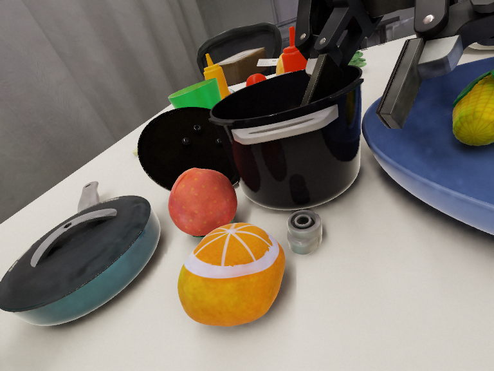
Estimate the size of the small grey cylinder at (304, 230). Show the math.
True span ≈ 2.9 cm
Edge pixels: (304, 209), (304, 254)
Span in the image = 254 − 209 = 45 px
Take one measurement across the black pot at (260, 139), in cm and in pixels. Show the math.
True span ≈ 9.6 cm
Edge pixels: (231, 164), (361, 117)
Span in the image = √((361 − 231)² + (164 − 117)²) = 138 px
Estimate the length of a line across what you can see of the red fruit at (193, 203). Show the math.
True span ≈ 5.2 cm
Edge pixels: (170, 216), (232, 184)
Span in the image = √((232 − 170)² + (216 − 184)²) = 70 px
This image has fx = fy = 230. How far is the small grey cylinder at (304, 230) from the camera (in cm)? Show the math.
Distance from the camera = focal length × true span / span in the image = 230 × 2.9 / 45 = 14.8 cm
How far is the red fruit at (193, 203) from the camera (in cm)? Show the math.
Distance from the camera = focal length × true span / span in the image = 230 × 5.2 / 70 = 17.1 cm
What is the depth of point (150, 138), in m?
0.245
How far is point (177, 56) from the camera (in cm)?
150.7
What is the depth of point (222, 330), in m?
0.124
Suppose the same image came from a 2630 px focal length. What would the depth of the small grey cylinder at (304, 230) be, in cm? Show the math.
Distance from the camera = focal length × true span / span in the image = 2630 × 2.9 / 45 = 169.5 cm
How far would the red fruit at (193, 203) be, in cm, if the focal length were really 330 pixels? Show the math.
Distance from the camera = focal length × true span / span in the image = 330 × 5.2 / 70 = 24.5 cm
